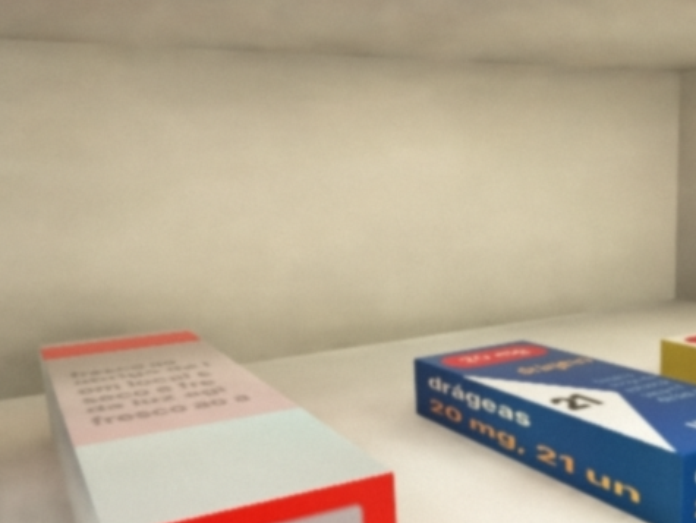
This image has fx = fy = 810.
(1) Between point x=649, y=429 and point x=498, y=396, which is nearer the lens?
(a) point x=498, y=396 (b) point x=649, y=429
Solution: b
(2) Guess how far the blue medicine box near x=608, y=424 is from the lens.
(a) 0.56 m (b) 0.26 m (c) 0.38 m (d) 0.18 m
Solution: d
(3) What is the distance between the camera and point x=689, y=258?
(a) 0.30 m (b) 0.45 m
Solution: b
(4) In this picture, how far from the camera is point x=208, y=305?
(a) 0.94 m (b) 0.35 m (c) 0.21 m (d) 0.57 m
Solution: b
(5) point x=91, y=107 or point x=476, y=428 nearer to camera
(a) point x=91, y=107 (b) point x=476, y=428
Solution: b
